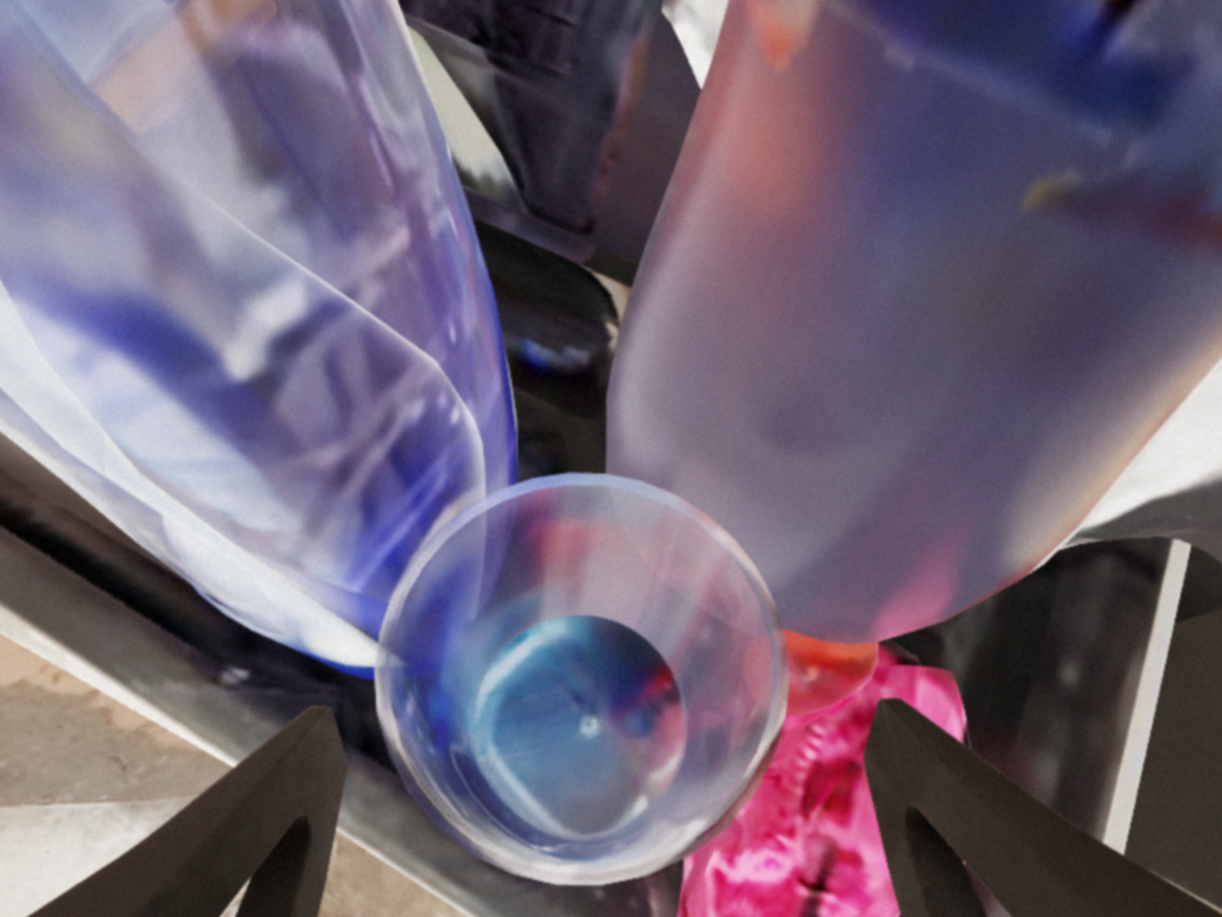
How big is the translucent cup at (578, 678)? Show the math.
Actual size ≈ 6.6 cm
Endpoints: (374, 671), (788, 687)
Apparent size = √((788 - 374)² + (687 - 671)²) = 414 px
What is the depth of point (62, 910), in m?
0.064
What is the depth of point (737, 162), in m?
0.080
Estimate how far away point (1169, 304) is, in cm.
6.3
